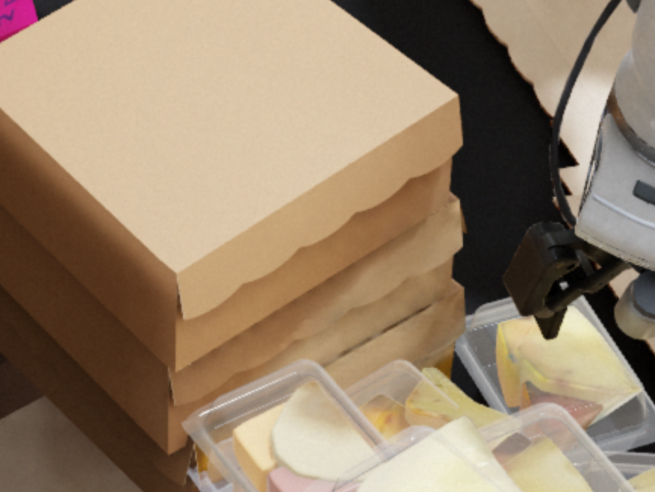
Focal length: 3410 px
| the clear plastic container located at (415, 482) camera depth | 1.86 meters |
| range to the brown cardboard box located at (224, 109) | 1.94 meters |
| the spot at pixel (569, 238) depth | 1.93 meters |
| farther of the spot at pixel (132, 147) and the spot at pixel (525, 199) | The spot at pixel (525, 199) |
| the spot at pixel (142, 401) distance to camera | 1.97 meters |
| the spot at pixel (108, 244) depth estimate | 1.90 meters |
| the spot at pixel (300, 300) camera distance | 1.96 meters |
